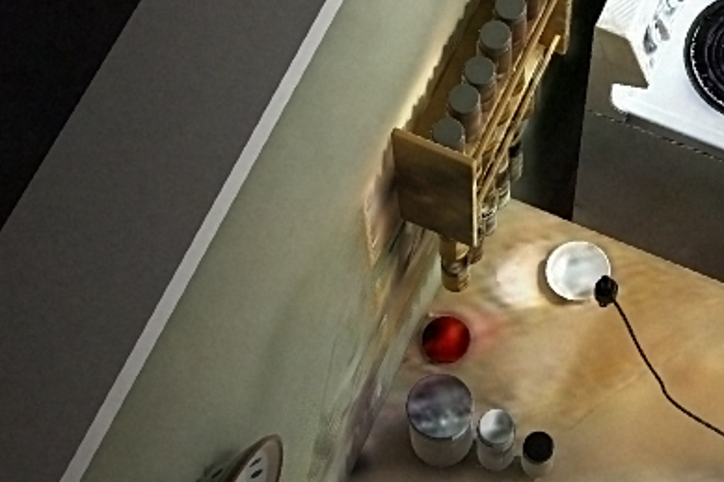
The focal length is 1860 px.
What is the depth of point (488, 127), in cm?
224.4
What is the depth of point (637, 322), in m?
2.850
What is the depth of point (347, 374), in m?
2.457
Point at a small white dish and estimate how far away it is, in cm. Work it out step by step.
Pixel: (568, 274)
Edges: (556, 293), (595, 245)
Span in pixels = √((595 - 556)² + (293 - 245)²) = 62 px
Actual span ≈ 9.9 cm
Depth = focal length · actual span / span in pixels = 1860 · 9.9 / 62 = 297.0 cm
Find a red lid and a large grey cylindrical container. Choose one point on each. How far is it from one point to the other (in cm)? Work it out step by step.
Red lid: at (449, 348), depth ≈ 281.0 cm
Large grey cylindrical container: at (430, 417), depth ≈ 260.9 cm
Gap across the image ≈ 6.5 cm
Depth gap = 281.0 - 260.9 = 20.1 cm
Total distance = √(gap across the image² + depth gap²) = √(6.5² + 20.1²) = 21.1 cm
